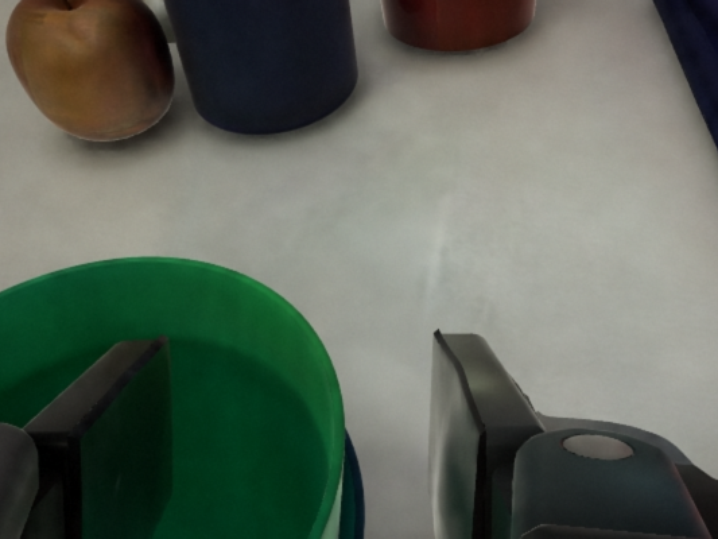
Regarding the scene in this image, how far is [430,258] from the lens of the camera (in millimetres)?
275

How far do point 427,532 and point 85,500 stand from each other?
147mm

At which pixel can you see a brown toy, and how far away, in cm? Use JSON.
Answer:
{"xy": [80, 53], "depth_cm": 30.5}

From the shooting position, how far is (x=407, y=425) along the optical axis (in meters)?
0.228

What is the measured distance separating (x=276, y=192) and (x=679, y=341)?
0.151 m

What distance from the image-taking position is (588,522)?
5.0cm

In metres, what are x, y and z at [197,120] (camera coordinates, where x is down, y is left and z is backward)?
(-0.064, 0.069, -0.352)

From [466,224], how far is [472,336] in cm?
18.6

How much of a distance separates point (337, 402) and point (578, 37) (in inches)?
11.64

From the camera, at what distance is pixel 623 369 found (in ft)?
0.765

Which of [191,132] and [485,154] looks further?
[191,132]

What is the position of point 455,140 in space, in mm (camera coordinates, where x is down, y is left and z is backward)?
(-50, -37, -320)

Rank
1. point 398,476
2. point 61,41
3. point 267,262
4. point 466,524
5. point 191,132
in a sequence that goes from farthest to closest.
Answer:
point 191,132 > point 61,41 > point 267,262 > point 398,476 > point 466,524

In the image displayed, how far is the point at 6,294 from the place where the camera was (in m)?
0.138

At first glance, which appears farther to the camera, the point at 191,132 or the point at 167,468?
the point at 191,132

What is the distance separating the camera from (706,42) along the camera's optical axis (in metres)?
0.333

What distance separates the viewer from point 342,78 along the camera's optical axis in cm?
33.5

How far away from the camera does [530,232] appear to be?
0.912 feet
